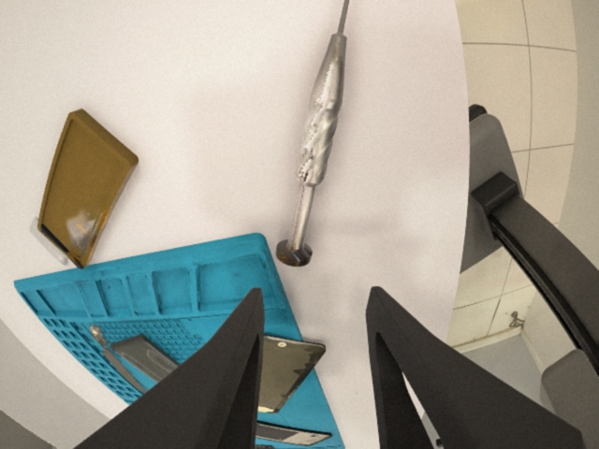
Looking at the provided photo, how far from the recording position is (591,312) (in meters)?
0.31

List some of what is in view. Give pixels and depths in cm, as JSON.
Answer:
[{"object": "long grey strip", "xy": [131, 378], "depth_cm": 25.9}, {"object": "grey phone battery", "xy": [148, 354], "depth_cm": 22.0}, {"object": "silver screwdriver", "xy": [312, 171], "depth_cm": 12.2}, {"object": "brownish-gold container", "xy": [79, 226], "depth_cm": 14.9}]

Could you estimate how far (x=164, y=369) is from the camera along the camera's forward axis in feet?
0.76

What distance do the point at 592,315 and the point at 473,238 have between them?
527 millimetres

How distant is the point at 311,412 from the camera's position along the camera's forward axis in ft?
0.93

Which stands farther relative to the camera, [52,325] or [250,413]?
[52,325]

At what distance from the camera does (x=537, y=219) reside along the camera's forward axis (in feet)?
1.74

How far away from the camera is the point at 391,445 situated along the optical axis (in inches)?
2.44

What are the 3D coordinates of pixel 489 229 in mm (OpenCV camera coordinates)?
(564, 15, 725)

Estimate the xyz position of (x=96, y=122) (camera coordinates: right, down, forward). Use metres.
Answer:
(-0.109, -0.055, 0.120)

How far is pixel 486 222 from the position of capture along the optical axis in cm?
71.5

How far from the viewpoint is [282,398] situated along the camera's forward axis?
0.832 feet

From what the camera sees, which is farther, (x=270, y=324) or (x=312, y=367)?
(x=312, y=367)

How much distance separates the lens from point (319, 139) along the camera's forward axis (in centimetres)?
11.5

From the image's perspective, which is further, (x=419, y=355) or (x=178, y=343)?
(x=178, y=343)

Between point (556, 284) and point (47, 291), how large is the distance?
792 millimetres

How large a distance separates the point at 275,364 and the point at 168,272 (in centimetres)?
11.5

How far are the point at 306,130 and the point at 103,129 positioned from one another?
0.353 ft
